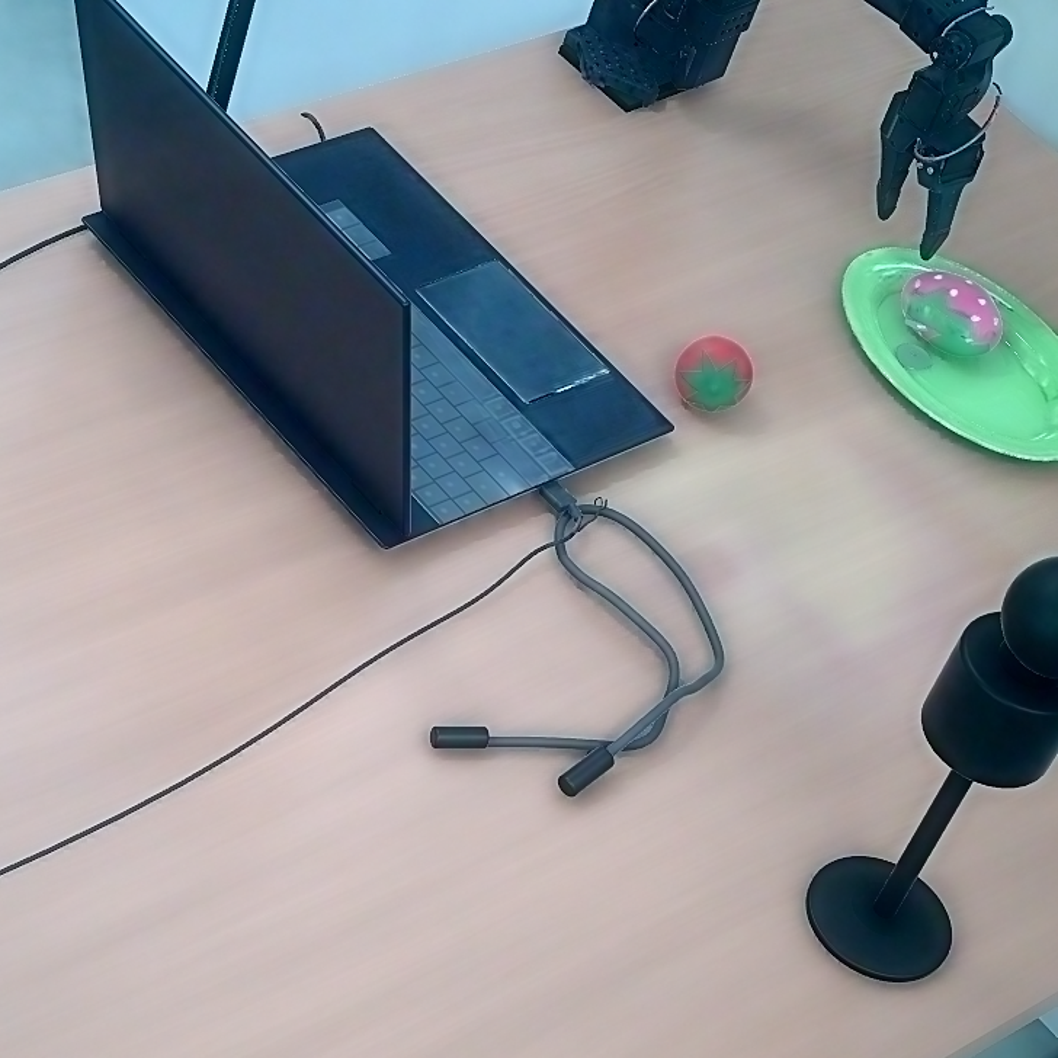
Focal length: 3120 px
estimated depth of the webcam located at (1000,695): 1.66 metres
straight-line distance the red strawberry located at (720,387) to the black cable located at (568,779): 0.37 metres
the pink strawberry located at (972,317) width: 0.08 metres
the red strawberry located at (720,387) grasp width: 0.05 metres
